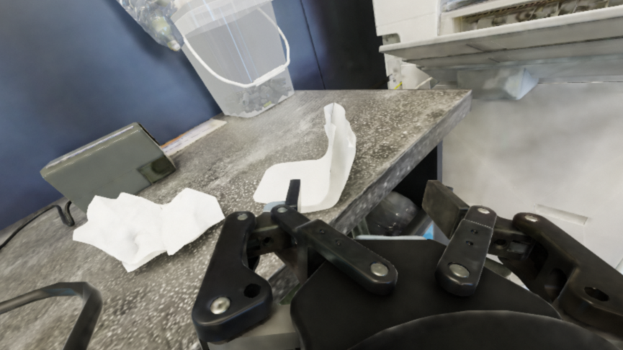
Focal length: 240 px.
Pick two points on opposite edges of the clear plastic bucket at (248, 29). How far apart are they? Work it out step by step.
Physical size ≈ 23.9 cm
Edges: (194, 68), (285, 36)
Size in pixels = sqrt((285 - 194)^2 + (68 - 36)^2) = 96 px
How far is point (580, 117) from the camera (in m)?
0.509
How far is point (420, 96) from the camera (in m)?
0.372
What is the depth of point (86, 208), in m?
0.397
